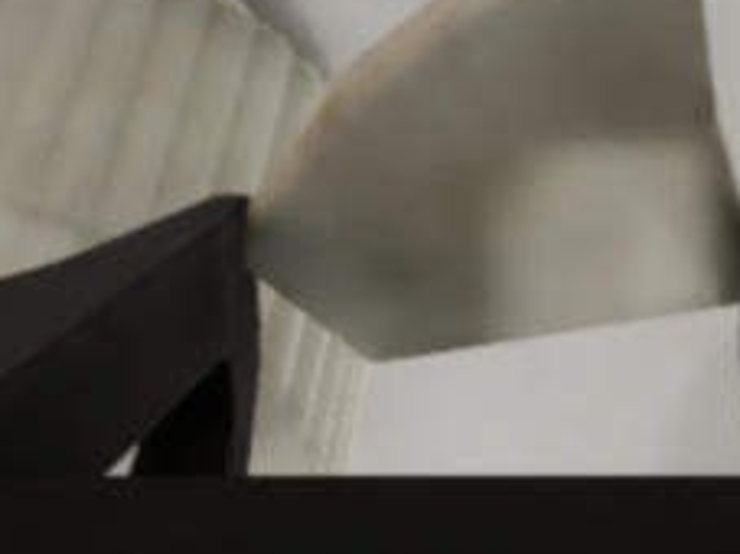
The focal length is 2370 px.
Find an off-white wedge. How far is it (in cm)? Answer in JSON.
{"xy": [519, 99], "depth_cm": 16.6}
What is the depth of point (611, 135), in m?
0.17
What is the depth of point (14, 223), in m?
0.20
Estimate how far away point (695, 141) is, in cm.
16.8
